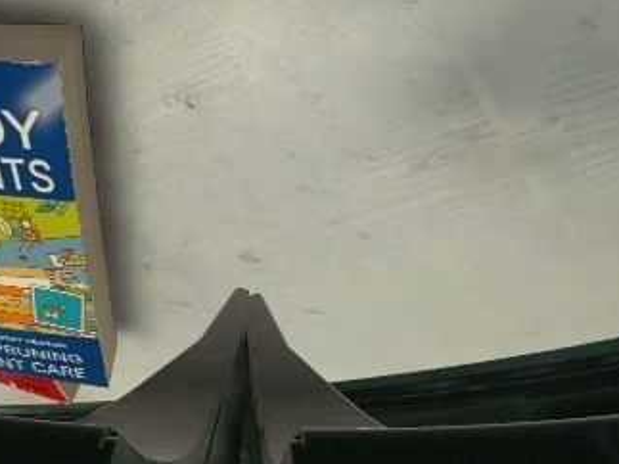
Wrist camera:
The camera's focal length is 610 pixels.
### The spot at column 432, row 453 or the spot at column 117, row 89: which one is farther away from the camera?
the spot at column 117, row 89

### What is the true 3D distance from the spot at column 340, row 217 to the spot at column 384, row 277 (inches)?
approx. 1.5 inches

### Could you estimate how far the spot at column 424, row 188 is from the camera (inches)?
approx. 8.7 inches

### What is the distance between the camera and the spot at column 340, row 217 (inches)?
approx. 9.4 inches

### What's the distance from my viewpoint to the spot at column 336, row 16 (inches)?
approx. 7.1 inches

### Which would the camera see as farther away: the spot at column 384, row 277 or the spot at column 575, row 355?
the spot at column 575, row 355

### Any idea how far the spot at column 575, row 355 is from the spot at column 336, row 16 (inches)?
approx. 8.8 inches

